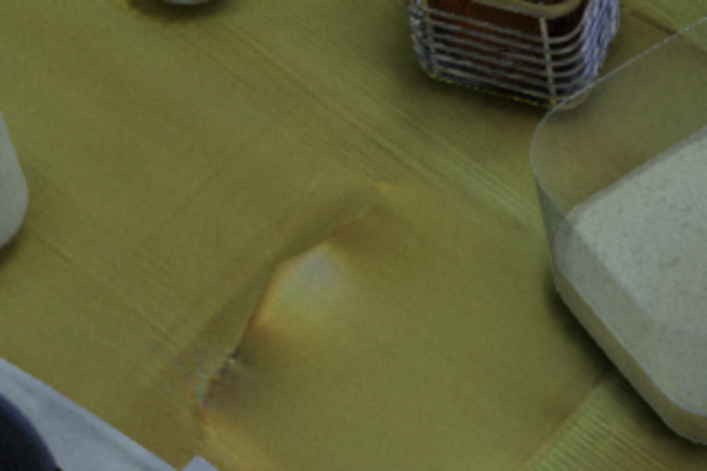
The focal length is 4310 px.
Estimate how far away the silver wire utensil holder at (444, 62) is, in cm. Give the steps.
Physical size ≈ 9.9 cm
Opposite edges: (414, 54), (606, 54)
Apparent size = 606 − 414 = 192 px
Depth = focal length × physical size ÷ apparent size = 4310 × 9.9 ÷ 192 = 222.2 cm
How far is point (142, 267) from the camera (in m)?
2.21
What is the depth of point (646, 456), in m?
2.11
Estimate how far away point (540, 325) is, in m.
2.16
